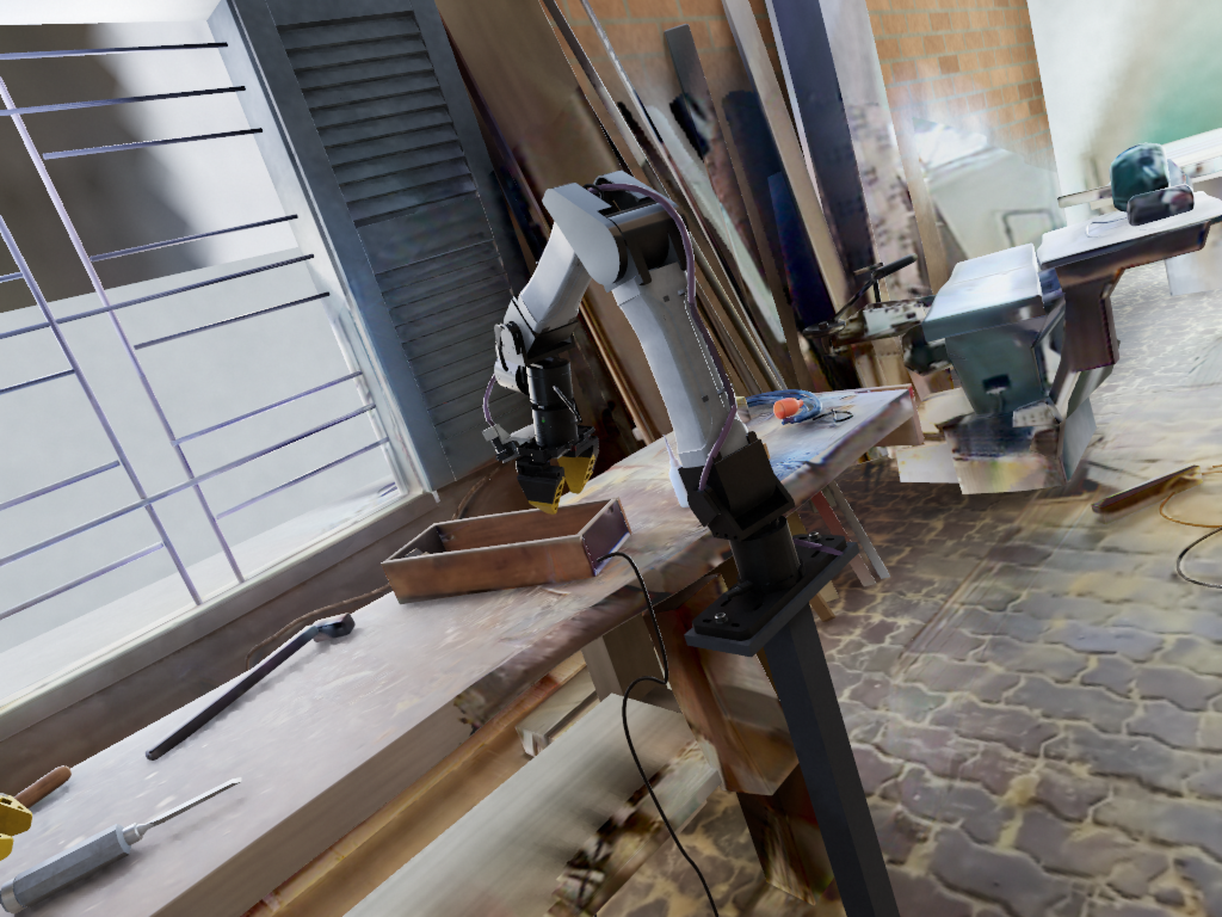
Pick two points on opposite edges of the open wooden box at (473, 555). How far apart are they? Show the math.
Real span ≈ 37.2 cm
Edge pixels: (383, 568), (632, 533)
Apparent span = √((632 − 383)² + (568 − 533)²) = 251 px
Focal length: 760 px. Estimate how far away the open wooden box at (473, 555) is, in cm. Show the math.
Depth = focal length × real span ÷ apparent span = 760 × 37.2 ÷ 251 = 112.6 cm
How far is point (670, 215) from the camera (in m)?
0.741
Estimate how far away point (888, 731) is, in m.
1.595
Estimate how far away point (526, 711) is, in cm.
210.1
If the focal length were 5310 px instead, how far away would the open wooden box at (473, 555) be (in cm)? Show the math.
Depth = focal length × real span ÷ apparent span = 5310 × 37.2 ÷ 251 = 787.0 cm
